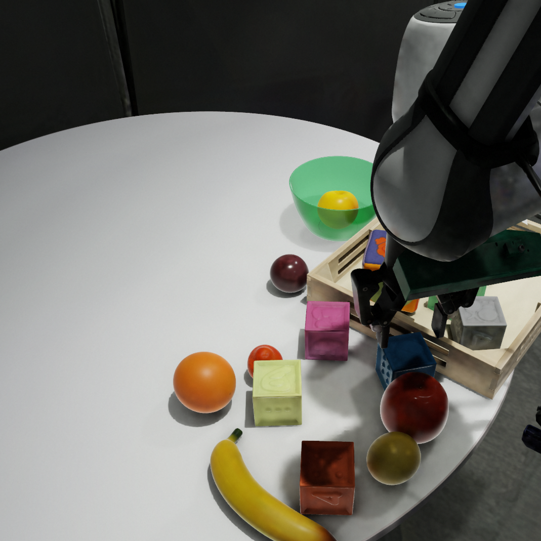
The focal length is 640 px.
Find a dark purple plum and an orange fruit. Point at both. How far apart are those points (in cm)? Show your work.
Dark purple plum: at (292, 276), depth: about 87.9 cm
Orange fruit: at (205, 380), depth: about 70.8 cm
Offset in the image plane: about 15.4 cm
Depth offset = 87.9 - 70.8 = 17.1 cm
Straight-line distance = sqrt(offset in the image plane^2 + depth offset^2) = sqrt(15.4^2 + 17.1^2) = 23.0 cm
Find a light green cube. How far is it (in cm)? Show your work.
Location: (268, 387)
Edge pixels: (276, 360), (278, 425)
Size in the image = sqrt((278 - 276)^2 + (425 - 360)^2) = 65 px
Actual size: about 7.5 cm
Depth = focal length * actual size / size in the image = 640 * 7.5 / 65 = 73.8 cm
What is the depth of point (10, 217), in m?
1.033
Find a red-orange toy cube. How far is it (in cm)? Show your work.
Location: (335, 476)
Edge pixels: (326, 514), (328, 441)
Size in the image = sqrt((328 - 326)^2 + (514 - 441)^2) = 73 px
Actual size: about 7.5 cm
Depth = focal length * actual size / size in the image = 640 * 7.5 / 73 = 65.8 cm
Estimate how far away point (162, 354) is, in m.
0.821
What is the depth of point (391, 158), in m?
0.427
